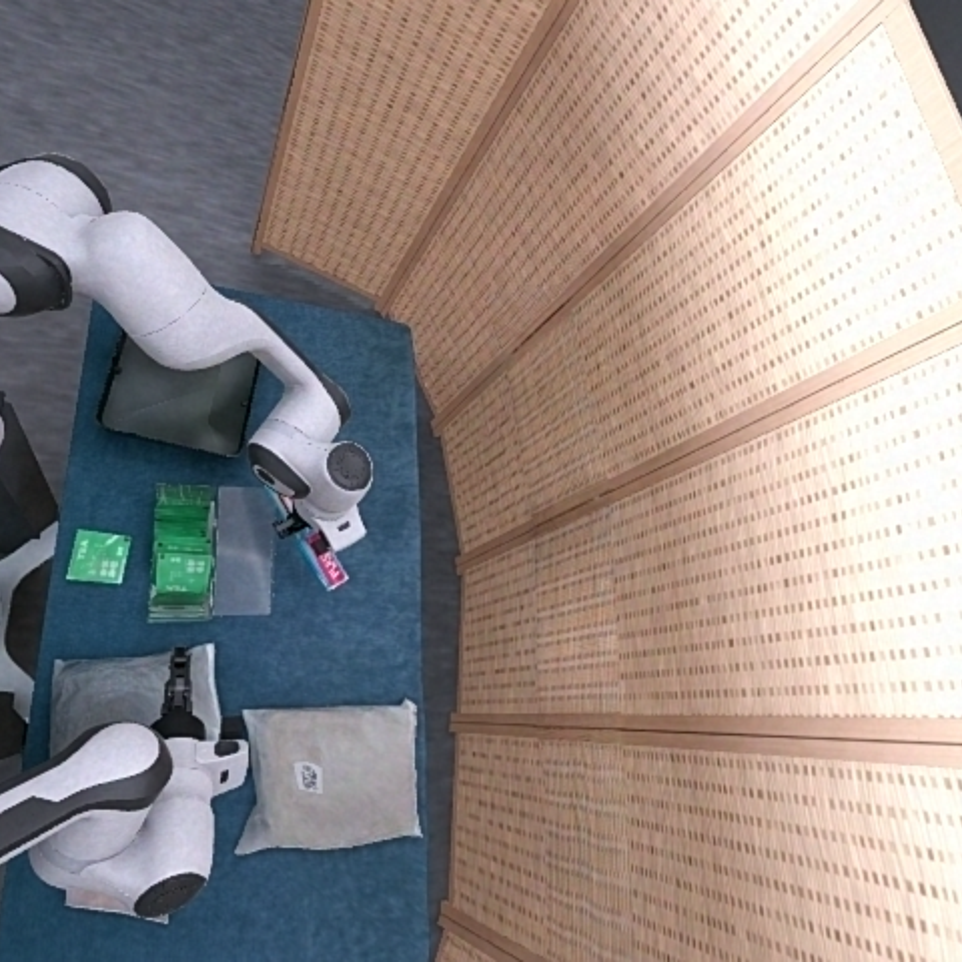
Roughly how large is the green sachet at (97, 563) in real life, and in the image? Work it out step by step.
Real size ≈ 8.7 cm
Endpoints: (95, 581), (102, 533)
Apparent size = √((102 - 95)² + (581 - 533)²) = 49 px
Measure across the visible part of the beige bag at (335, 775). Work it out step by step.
Real size ≈ 30.3 cm
Endpoints: (254, 780), (416, 771)
Apparent size = √((416 - 254)² + (780 - 771)²) = 162 px
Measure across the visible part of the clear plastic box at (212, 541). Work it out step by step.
Real size ≈ 24.6 cm
Endpoints: (210, 620), (215, 487)
Apparent size = √((215 - 210)² + (620 - 487)²) = 133 px
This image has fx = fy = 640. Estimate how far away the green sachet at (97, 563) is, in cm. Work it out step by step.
Depth = focal length · real size / apparent size = 640 · 8.7 / 49 = 113.6 cm
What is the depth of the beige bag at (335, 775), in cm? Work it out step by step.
Depth = focal length · real size / apparent size = 640 · 30.3 / 162 = 119.7 cm
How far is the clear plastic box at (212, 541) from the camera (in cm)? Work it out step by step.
Depth = focal length · real size / apparent size = 640 · 24.6 / 133 = 118.4 cm
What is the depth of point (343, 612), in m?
1.321
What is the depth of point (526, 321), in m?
1.782
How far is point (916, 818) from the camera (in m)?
0.803
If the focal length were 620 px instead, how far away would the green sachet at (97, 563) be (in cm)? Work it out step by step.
Depth = focal length · real size / apparent size = 620 · 8.7 / 49 = 110.1 cm
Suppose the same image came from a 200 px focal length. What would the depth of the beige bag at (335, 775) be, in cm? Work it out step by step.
Depth = focal length · real size / apparent size = 200 · 30.3 / 162 = 37.4 cm
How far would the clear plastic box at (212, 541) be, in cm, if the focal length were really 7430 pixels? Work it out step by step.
Depth = focal length · real size / apparent size = 7430 · 24.6 / 133 = 1374.3 cm
